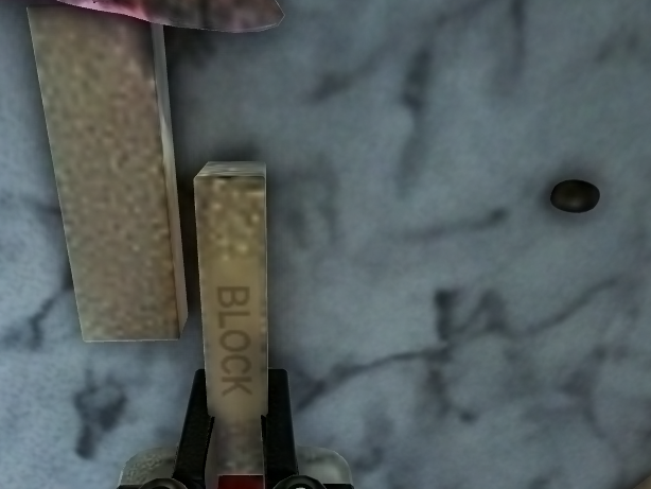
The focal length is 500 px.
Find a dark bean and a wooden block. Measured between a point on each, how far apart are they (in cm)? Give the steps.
Dark bean: at (580, 191), depth ≈ 12.1 cm
Wooden block: at (222, 228), depth ≈ 10.3 cm
Gap in the image plane ≈ 8.7 cm
Depth gap = 12.1 − 10.3 = 1.8 cm
Distance = √(gap in the image plane² + depth gap²) = √(8.7² + 1.8²) = 8.9 cm
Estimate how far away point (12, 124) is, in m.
0.121
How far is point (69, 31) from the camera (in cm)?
10.0
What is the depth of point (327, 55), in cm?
11.5
